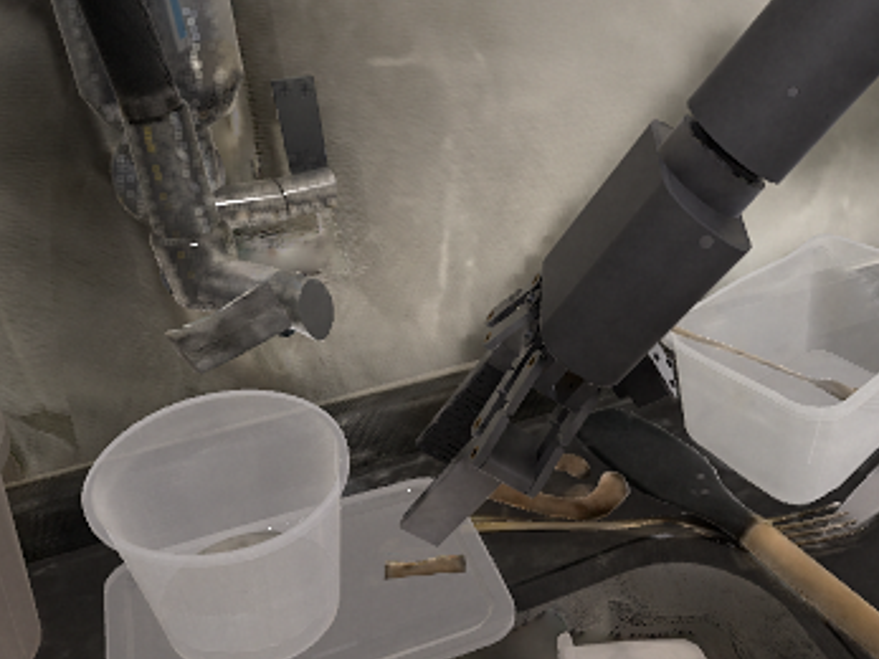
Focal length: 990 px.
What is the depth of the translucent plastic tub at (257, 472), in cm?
45.9
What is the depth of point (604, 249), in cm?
37.7
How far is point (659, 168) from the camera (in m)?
0.37
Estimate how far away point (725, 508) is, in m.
0.52
